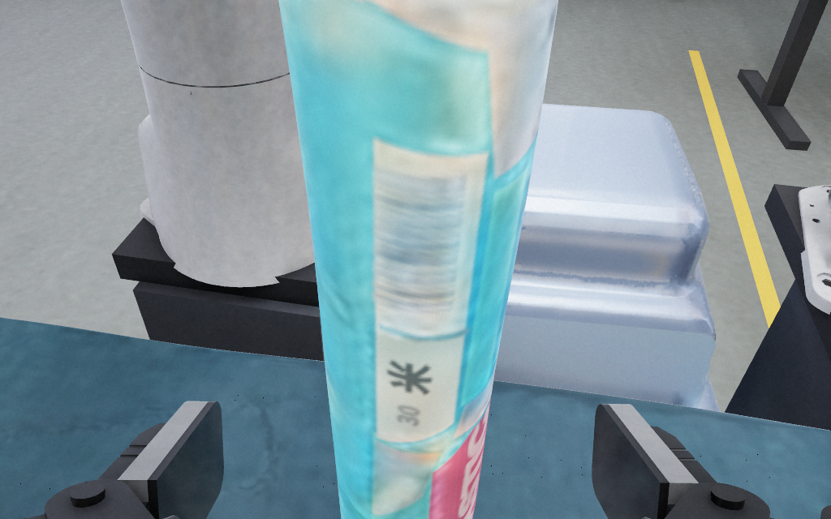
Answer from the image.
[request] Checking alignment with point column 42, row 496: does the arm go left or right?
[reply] left
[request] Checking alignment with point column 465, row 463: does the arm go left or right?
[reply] right
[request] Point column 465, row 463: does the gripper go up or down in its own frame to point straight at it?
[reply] down
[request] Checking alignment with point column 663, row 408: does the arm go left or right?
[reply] right
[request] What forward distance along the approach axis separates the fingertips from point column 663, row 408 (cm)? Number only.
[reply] 22.4
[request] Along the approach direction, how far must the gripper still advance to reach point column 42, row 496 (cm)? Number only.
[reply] 16.9
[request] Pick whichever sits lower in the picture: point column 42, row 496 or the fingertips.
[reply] point column 42, row 496
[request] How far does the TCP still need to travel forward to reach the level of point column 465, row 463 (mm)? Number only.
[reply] 13
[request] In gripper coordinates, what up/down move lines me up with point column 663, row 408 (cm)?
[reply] down 9.2
